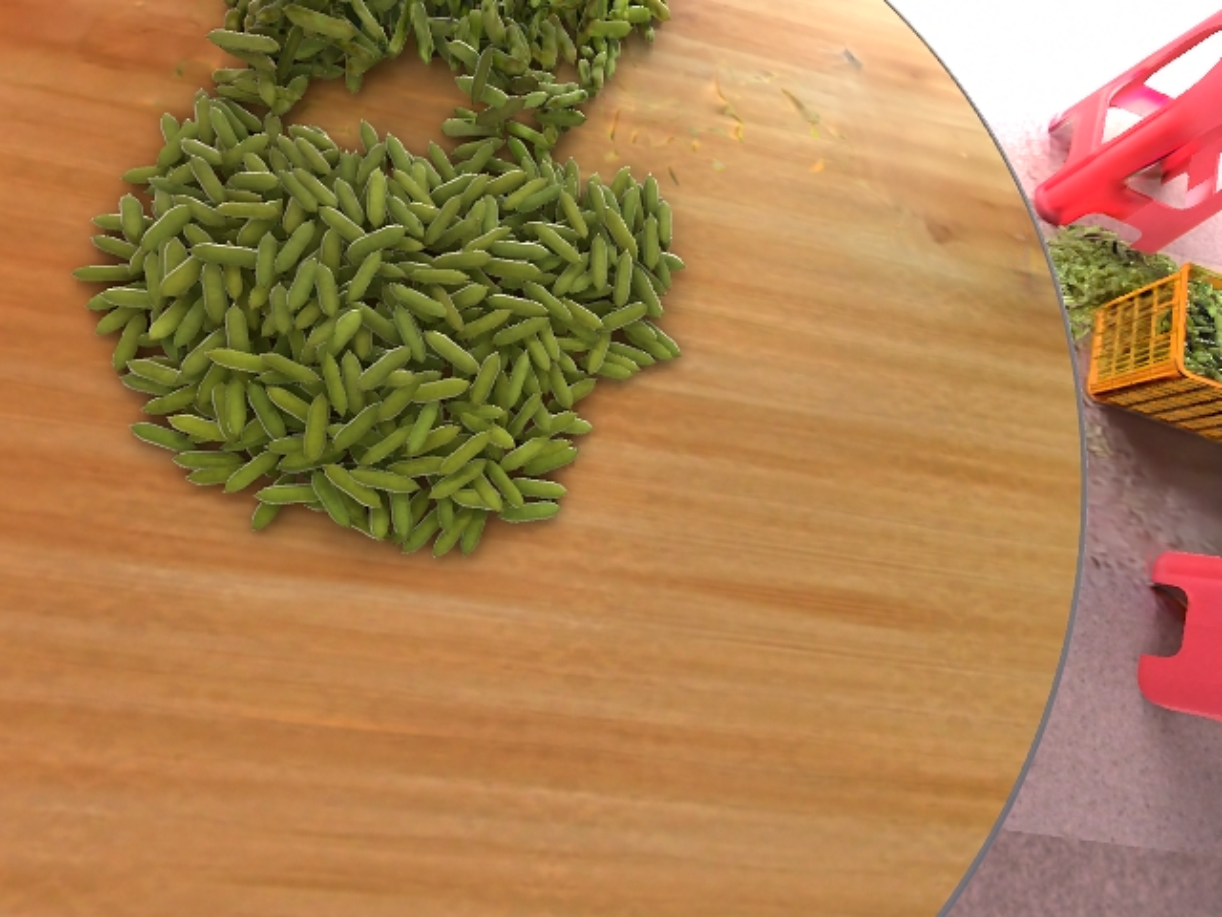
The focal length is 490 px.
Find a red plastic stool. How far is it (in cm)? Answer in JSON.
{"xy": [1196, 130], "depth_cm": 115.6}
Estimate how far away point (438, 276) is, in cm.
36.7
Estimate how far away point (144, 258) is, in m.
0.364
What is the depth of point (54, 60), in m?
0.400
